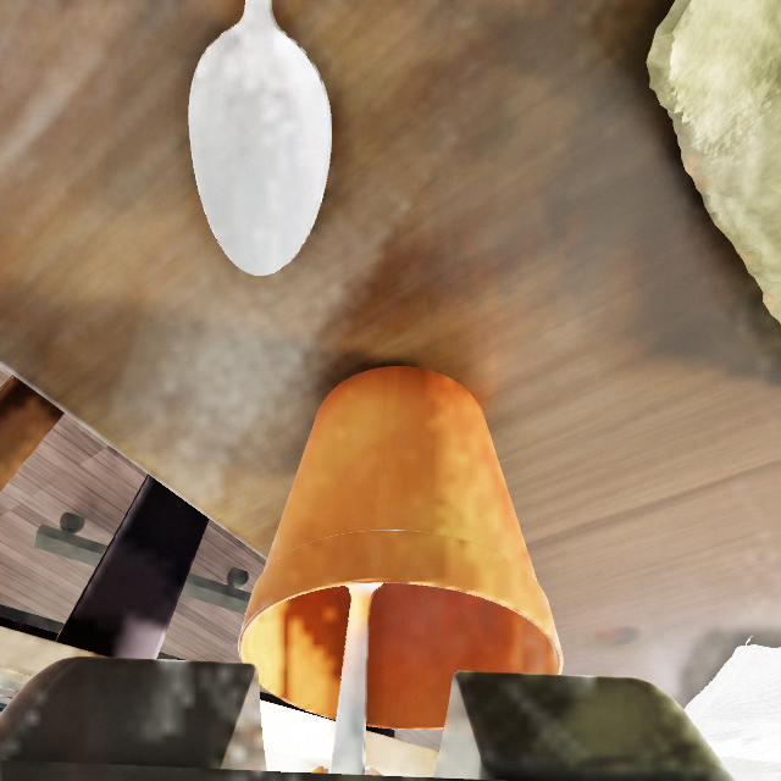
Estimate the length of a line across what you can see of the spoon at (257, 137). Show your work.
True size ≈ 3.4 cm
Edges: (190, 137), (331, 137)
Size in the image = 331 - 190 = 141 px
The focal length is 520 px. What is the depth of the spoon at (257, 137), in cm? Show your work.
Distance from the camera = focal length · true size / size in the image = 520 · 3.4 / 141 = 12.5 cm
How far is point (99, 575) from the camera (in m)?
0.44
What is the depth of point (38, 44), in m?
0.12
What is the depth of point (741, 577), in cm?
23.3
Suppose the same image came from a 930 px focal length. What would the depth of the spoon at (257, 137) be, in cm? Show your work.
Distance from the camera = focal length · true size / size in the image = 930 · 3.4 / 141 = 22.4 cm
